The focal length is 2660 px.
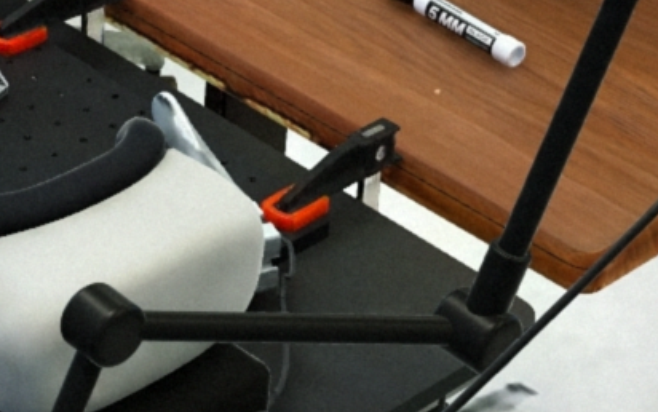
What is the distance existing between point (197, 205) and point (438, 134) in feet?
1.199

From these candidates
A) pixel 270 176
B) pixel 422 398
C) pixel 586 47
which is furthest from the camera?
pixel 270 176

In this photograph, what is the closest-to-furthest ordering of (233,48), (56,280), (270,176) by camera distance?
(56,280), (270,176), (233,48)

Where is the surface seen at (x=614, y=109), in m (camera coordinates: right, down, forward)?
(0.188, -0.064, 1.759)

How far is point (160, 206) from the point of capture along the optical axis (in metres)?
1.372

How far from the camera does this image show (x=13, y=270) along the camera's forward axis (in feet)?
4.357

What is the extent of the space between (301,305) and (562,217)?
18.0 centimetres

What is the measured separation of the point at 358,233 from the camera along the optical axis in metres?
1.653

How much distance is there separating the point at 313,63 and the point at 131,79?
0.123 meters

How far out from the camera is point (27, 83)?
5.726ft

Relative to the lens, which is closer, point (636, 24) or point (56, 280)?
point (56, 280)

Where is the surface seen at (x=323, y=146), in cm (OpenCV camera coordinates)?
(-0.4, -3.9, 174.0)

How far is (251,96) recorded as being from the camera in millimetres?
1772

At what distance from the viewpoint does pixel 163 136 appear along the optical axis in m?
1.414

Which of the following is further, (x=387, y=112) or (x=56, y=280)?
(x=387, y=112)

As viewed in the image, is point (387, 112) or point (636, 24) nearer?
point (387, 112)

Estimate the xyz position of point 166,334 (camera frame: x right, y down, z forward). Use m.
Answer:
(-0.077, 0.061, 1.253)

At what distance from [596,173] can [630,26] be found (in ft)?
0.643

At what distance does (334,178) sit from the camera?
65.07 inches

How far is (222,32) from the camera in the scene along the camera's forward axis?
1.801 m

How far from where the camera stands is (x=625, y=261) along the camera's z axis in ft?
5.374

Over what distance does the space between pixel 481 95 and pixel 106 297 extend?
57.3 centimetres

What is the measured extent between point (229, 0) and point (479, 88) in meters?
0.194
